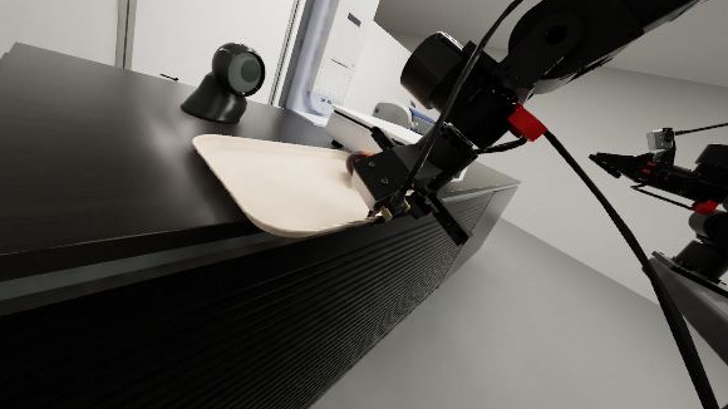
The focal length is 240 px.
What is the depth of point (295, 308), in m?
0.385
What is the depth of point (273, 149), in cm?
42.6
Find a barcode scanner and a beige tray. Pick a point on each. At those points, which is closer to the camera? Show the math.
Barcode scanner: pixel (231, 92), depth: about 46.9 cm
Beige tray: pixel (267, 183), depth: about 31.5 cm
Compare the depths: 31.5 < 46.9
Closer to the camera: beige tray
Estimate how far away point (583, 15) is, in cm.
17.4
